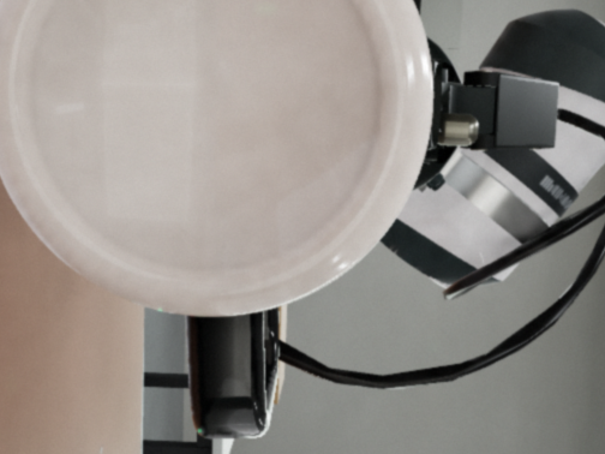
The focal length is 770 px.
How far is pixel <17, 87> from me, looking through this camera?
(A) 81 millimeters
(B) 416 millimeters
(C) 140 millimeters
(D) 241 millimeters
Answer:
(C) 140 millimeters
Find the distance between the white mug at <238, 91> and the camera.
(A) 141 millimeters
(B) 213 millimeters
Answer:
(A) 141 millimeters
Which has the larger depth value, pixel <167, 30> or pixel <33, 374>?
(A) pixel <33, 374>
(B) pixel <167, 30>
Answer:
(A) pixel <33, 374>
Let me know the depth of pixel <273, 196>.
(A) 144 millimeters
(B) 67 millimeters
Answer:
(A) 144 millimeters
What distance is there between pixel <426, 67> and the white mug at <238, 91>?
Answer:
35 millimeters.
